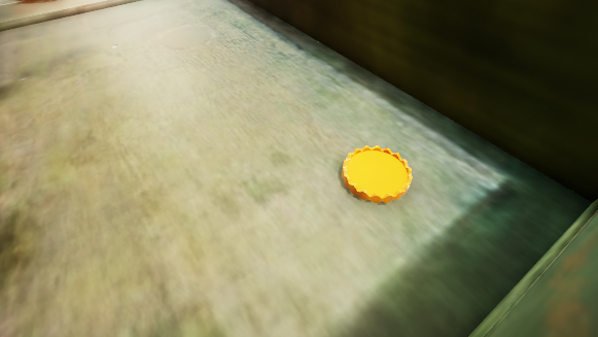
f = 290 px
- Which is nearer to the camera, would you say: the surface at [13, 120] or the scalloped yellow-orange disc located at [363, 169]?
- The scalloped yellow-orange disc located at [363, 169]
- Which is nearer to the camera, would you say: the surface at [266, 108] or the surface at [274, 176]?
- The surface at [274, 176]
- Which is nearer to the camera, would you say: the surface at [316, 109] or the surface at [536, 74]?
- The surface at [536, 74]
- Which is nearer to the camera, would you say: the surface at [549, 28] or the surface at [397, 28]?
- The surface at [549, 28]
